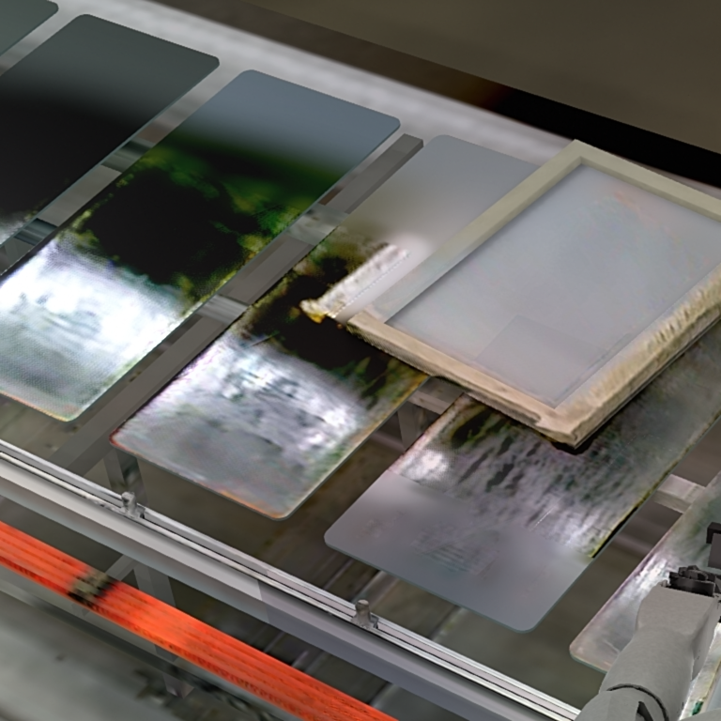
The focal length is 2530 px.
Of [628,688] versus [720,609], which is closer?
[628,688]

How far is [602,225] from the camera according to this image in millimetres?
4398

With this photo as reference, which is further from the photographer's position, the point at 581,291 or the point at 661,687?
the point at 581,291

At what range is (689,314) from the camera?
4.166 meters

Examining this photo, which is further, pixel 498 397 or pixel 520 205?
pixel 520 205

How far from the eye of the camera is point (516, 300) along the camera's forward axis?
427.8 centimetres

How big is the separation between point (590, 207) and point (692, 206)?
0.180 meters

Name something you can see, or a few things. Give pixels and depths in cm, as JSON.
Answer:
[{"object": "wooden framed screen", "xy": [633, 252], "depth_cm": 433.4}]

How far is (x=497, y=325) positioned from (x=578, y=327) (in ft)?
0.452

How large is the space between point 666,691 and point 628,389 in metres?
0.961

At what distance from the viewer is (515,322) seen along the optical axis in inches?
166.78

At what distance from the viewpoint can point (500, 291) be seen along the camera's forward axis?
430.2 centimetres

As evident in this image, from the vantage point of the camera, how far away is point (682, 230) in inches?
171.63

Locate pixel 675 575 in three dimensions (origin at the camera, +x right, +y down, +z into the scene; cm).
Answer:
(42.7, 29.2, 342.6)

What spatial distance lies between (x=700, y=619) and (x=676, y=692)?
160 millimetres

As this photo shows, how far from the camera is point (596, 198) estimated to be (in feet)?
14.624

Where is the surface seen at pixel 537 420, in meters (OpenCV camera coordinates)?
(0.282, 0.095, 4.025)

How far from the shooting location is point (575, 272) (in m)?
4.313
